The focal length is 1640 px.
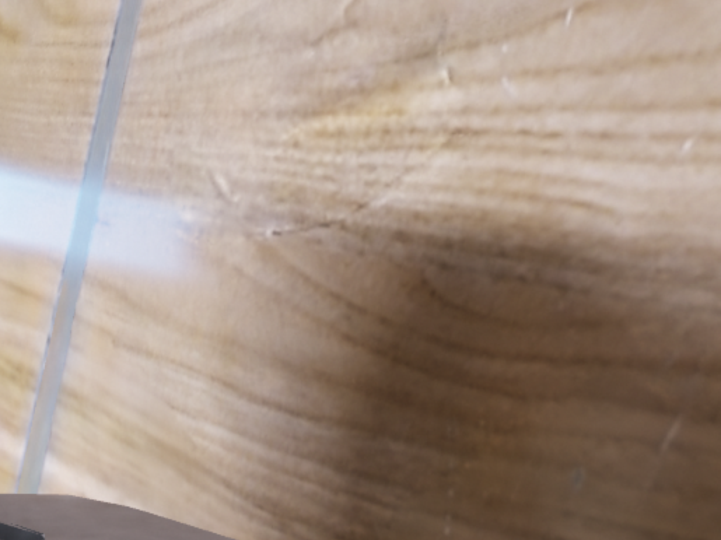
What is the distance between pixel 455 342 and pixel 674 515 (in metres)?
0.08

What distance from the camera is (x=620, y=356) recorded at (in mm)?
331

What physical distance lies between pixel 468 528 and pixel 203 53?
20.7 centimetres

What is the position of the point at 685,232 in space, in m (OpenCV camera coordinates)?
(0.064, -0.007, 0.322)

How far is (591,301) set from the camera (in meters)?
0.34

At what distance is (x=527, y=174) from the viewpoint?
366 mm

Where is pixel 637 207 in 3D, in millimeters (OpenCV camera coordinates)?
(56, -13, 334)

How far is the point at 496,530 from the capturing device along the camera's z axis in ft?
1.16

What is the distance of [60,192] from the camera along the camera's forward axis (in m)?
0.59

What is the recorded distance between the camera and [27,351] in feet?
1.93

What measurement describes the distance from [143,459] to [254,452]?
65 mm

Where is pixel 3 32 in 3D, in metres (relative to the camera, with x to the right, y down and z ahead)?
(-0.144, -0.096, 0.666)

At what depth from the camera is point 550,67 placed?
1.200ft

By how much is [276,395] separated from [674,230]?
14.9 cm

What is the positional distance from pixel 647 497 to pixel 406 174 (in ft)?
0.39

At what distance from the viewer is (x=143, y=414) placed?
19.79 inches

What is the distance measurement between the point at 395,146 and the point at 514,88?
47 mm

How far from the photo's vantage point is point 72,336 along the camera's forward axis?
55.7 cm
